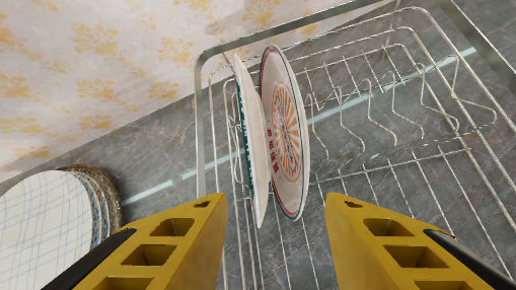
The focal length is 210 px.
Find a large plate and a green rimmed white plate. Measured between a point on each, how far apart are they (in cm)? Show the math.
Large plate: pixel (103, 200), depth ≈ 32.5 cm
Green rimmed white plate: pixel (260, 187), depth ≈ 15.1 cm
Offset across the image ≈ 26.8 cm
Depth offset = 32.5 − 15.1 = 17.4 cm
Straight-line distance = √(offset across the image² + depth offset²) = √(26.8² + 17.4²) = 32.0 cm
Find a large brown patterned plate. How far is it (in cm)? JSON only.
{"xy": [114, 202], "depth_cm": 32.8}
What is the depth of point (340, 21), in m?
0.378
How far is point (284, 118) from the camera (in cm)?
22.7
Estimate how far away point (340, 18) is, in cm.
37.2
